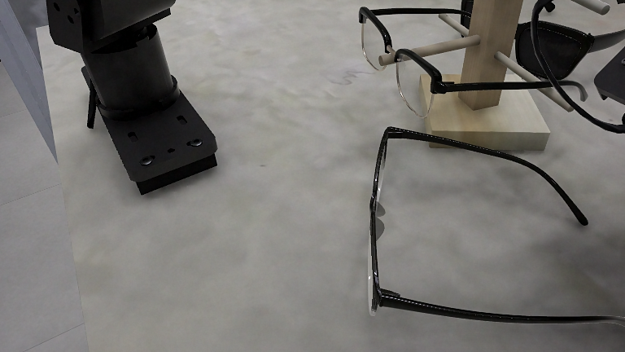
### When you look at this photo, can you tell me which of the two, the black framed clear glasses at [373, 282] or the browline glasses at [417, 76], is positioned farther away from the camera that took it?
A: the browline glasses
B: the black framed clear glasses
A

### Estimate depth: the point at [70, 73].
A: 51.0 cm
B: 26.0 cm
A

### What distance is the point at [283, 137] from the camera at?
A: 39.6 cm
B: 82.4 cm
A

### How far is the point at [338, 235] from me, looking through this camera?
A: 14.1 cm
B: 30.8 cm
B

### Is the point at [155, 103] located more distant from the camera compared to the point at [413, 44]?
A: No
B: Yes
A

